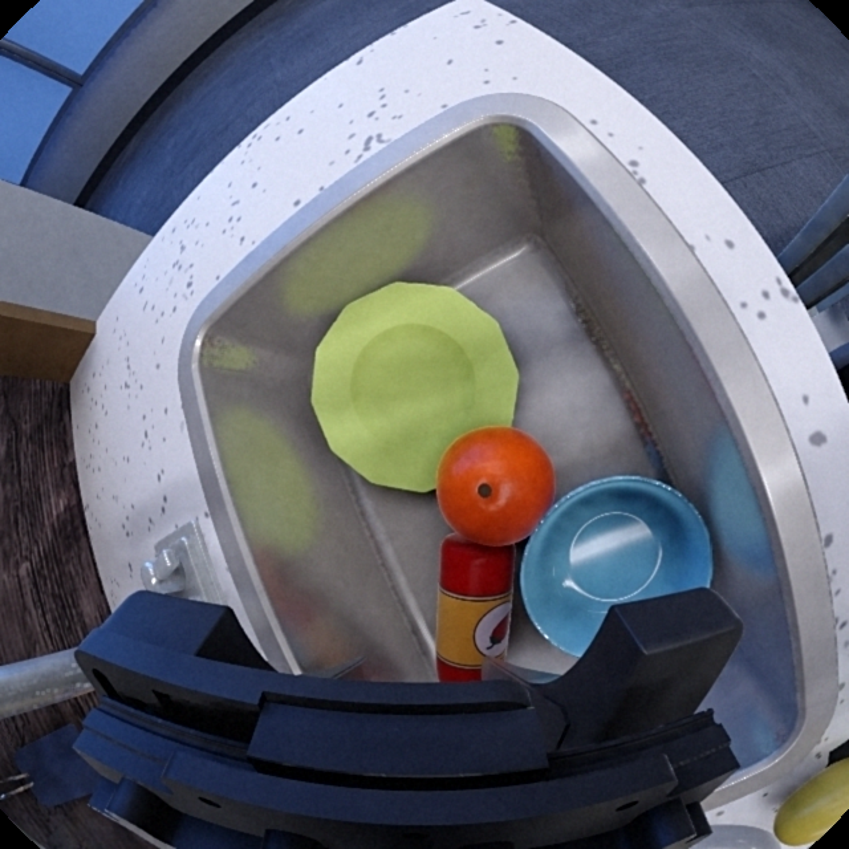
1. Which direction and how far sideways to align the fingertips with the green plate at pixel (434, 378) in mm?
Right by 4 millimeters.
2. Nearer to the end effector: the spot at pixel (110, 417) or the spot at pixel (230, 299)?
The spot at pixel (230, 299).
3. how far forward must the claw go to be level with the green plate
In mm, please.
Around 77 millimeters.
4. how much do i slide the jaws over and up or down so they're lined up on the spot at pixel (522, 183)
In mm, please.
Right by 39 millimeters, up by 187 millimeters.
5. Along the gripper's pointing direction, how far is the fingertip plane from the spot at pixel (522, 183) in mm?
Around 51 millimeters.
